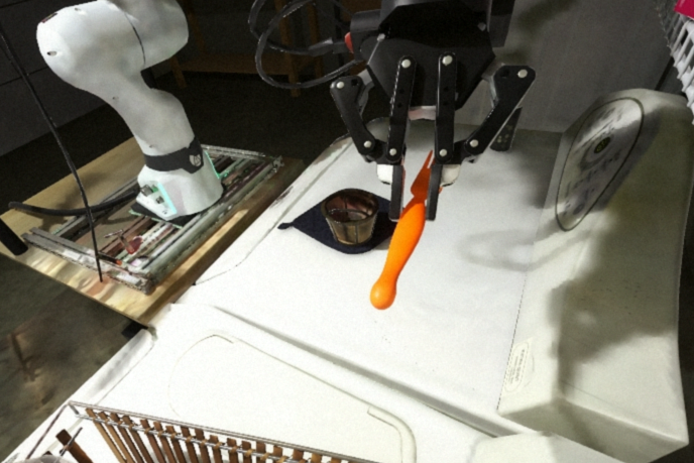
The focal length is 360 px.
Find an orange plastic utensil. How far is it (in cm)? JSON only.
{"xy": [406, 239], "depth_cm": 23.7}
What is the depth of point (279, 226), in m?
0.66
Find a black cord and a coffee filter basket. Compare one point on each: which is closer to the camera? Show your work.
Black cord: at (65, 213), depth ≈ 89.6 cm
Coffee filter basket: at (357, 231), depth ≈ 55.8 cm
Compare the depths: 55.8 < 89.6
Answer: coffee filter basket
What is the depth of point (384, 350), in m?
0.46
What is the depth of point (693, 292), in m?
0.80
